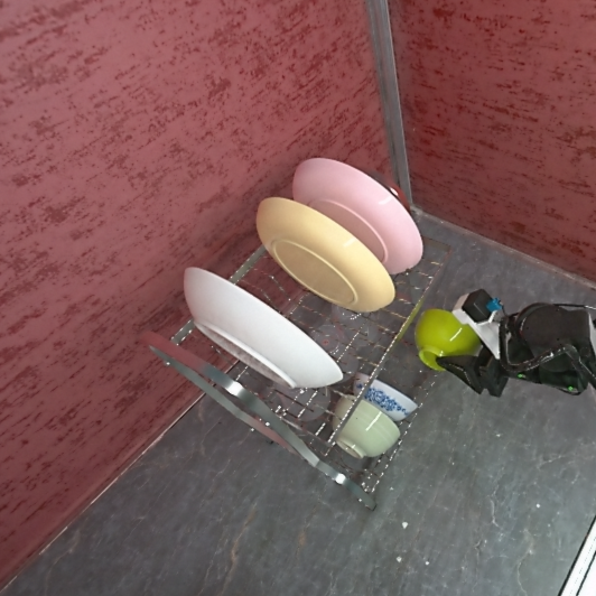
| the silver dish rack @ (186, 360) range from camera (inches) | 17.3 |
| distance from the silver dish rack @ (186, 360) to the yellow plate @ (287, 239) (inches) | 6.4 |
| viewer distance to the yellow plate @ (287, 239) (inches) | 19.0 |
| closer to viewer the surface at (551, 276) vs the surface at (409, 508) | surface at (409, 508) |
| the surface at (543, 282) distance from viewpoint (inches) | 31.4 |
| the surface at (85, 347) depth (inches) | 28.9 |
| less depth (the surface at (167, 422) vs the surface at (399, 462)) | surface at (399, 462) |
